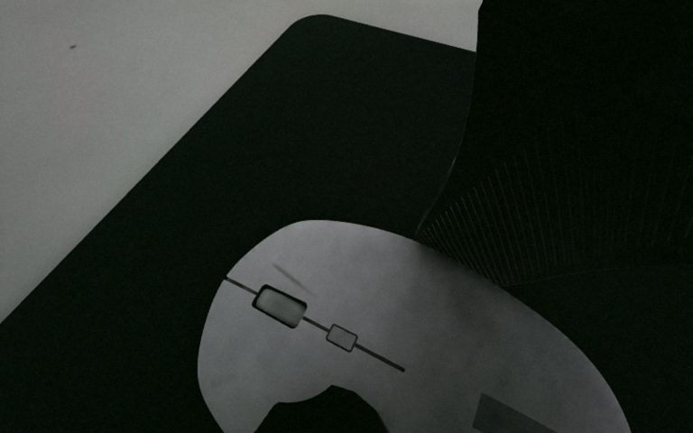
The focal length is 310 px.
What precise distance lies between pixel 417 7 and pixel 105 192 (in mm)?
193

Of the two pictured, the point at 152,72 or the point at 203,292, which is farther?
the point at 152,72

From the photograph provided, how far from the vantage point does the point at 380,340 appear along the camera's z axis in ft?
0.200

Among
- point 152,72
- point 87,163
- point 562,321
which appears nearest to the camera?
point 562,321

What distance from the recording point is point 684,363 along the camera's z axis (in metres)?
0.089

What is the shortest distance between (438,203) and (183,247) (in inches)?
3.91

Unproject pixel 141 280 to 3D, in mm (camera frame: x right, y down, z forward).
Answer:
(-76, 24, 113)

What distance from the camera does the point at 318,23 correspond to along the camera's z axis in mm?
177

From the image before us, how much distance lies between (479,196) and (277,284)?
2.03 inches

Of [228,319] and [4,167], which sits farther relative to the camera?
[4,167]

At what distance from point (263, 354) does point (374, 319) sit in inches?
1.04

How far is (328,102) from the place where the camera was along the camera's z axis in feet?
0.483

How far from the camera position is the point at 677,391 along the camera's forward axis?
8.6 centimetres

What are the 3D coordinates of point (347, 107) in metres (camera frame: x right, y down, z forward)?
(0.001, -0.051, 0.145)

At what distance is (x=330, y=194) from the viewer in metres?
0.124

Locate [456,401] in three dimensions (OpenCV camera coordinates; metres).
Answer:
(0.019, 0.032, 0.053)

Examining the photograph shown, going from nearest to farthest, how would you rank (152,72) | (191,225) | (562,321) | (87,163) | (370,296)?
(370,296) < (562,321) < (191,225) < (87,163) < (152,72)

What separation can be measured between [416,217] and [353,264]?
0.163 ft

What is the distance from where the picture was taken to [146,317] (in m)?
0.107

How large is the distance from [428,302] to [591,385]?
0.108 feet

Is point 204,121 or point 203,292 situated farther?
point 204,121

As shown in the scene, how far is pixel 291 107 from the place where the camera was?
14.7 cm

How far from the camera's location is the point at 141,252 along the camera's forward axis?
118 mm
